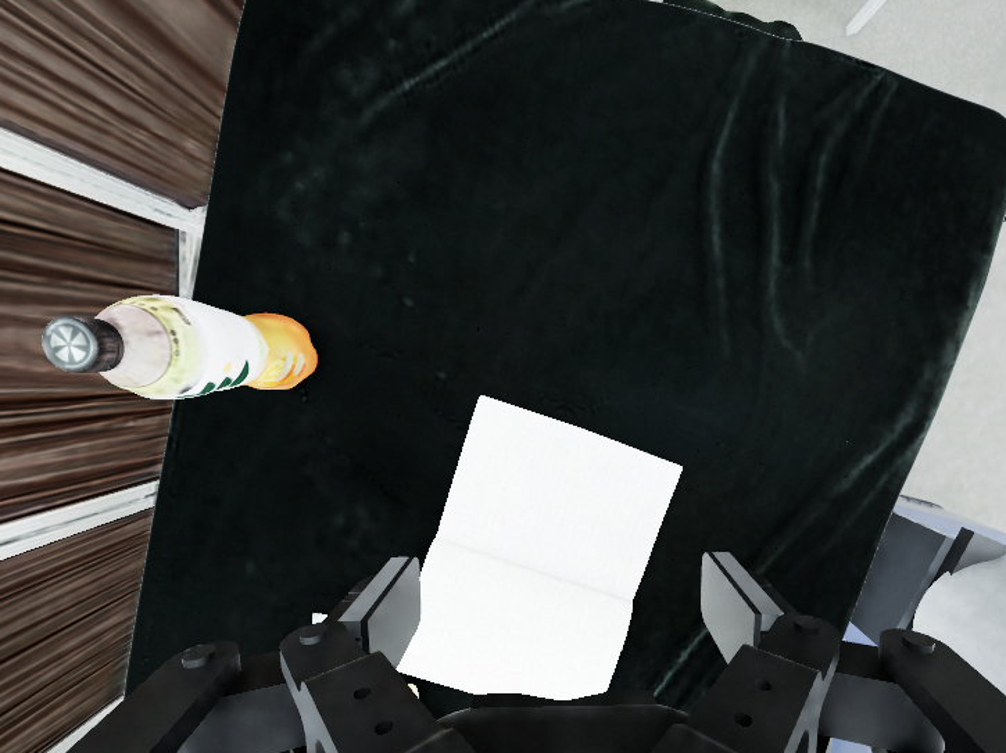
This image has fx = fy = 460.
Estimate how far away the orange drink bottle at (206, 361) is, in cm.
31.4
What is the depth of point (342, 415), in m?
0.45
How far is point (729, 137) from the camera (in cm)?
42.3
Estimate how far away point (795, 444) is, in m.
0.46
